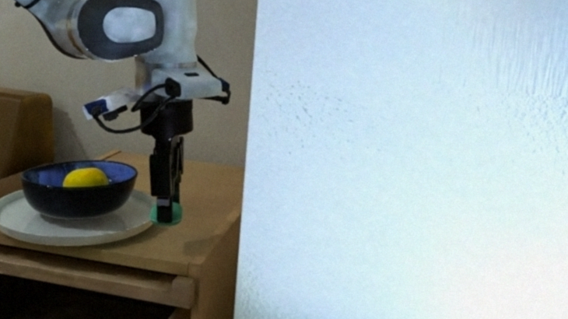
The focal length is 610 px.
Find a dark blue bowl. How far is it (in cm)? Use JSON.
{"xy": [86, 205], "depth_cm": 91.1}
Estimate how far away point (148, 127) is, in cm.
83.5
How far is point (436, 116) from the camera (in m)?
0.53
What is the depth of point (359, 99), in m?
0.55
